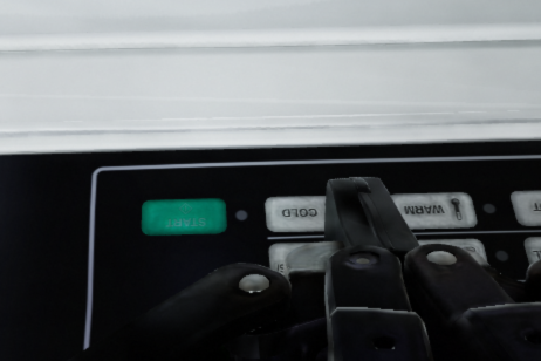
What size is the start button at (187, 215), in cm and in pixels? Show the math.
Actual size: about 2.3 cm
Edge pixels: (141, 217), (225, 215)
Apparent size = sqrt((225 - 141)^2 + (217 - 215)^2) = 84 px
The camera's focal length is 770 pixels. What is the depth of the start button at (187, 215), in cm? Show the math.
Depth = focal length * actual size / apparent size = 770 * 2.3 / 84 = 21.1 cm
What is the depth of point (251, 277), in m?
0.121
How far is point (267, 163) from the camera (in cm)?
22.4
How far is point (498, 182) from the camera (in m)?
0.219
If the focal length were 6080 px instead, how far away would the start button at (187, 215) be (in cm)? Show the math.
Depth = focal length * actual size / apparent size = 6080 * 2.3 / 84 = 166.5 cm
